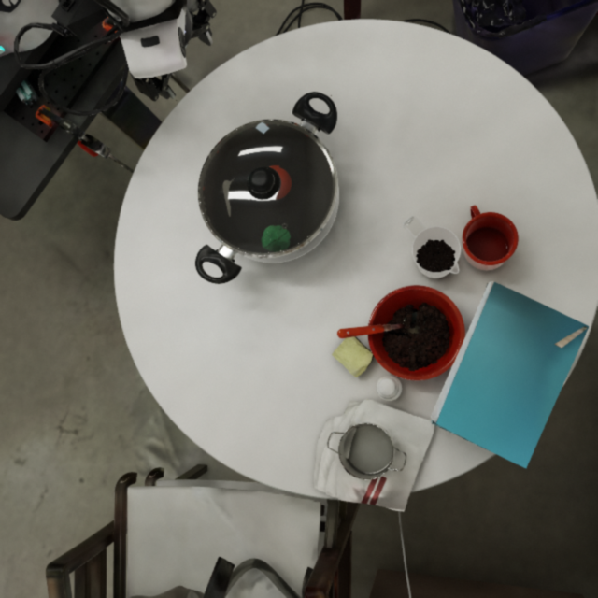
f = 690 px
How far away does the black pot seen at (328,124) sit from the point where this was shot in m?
1.20 m
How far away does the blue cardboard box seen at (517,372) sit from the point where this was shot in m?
1.02 m
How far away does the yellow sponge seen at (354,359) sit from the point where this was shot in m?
1.22 m
